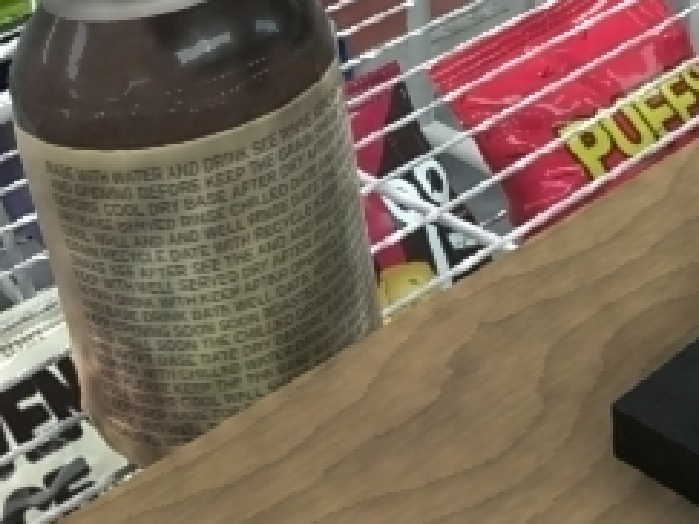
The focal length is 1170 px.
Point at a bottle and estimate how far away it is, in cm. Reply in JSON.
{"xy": [257, 277], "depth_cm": 21.8}
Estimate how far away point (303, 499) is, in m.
0.142
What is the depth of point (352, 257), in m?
0.234
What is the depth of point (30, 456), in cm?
44.1
